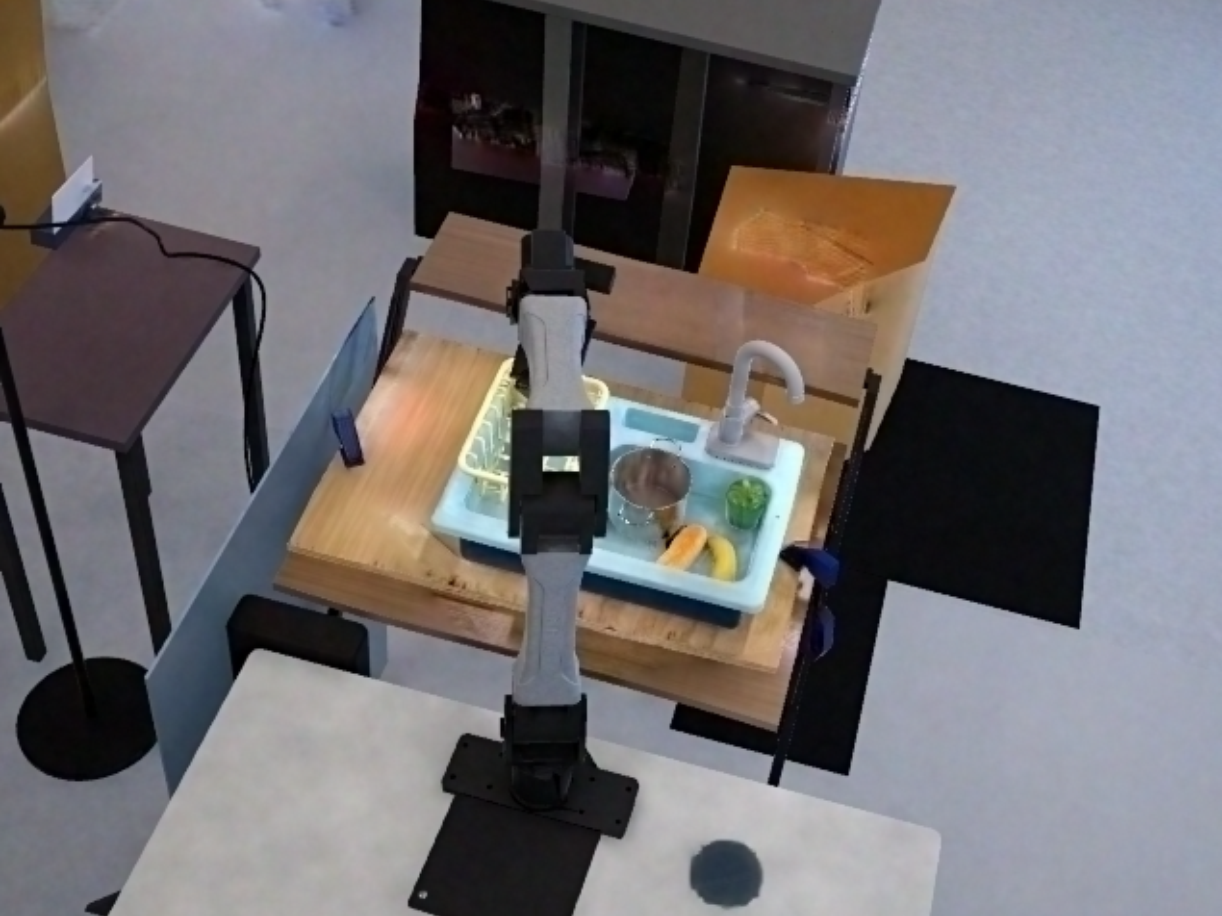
Length of the straight line joining the grey toy faucet located at (755, 449) and the grey toy faucet spout located at (732, 410)? 0.06 metres
Confirm or deny: the silver metal pot is wider than 0.06 metres. Write 1 for yes and 0 for no. 1
Estimate the distance that separates the black rounded rectangular block located at (331, 634) and the yellow dish rack located at (474, 432). 0.27 metres
what depth is the black rounded rectangular block located at (331, 634) at 1.84 metres
